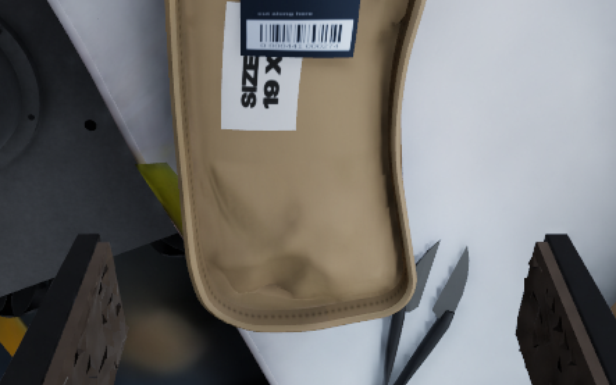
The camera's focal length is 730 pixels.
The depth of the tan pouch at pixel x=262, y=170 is 240 millimeters.
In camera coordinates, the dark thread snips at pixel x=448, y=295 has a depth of 322 millimeters.
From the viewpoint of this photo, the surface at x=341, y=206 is 246 millimeters away.
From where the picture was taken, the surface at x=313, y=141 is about 235 millimeters away.
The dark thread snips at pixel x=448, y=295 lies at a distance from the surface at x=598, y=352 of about 211 millimeters.
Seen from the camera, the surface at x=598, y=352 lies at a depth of 113 millimeters.
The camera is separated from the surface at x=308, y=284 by 263 millimeters.
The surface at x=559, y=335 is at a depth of 124 millimeters.
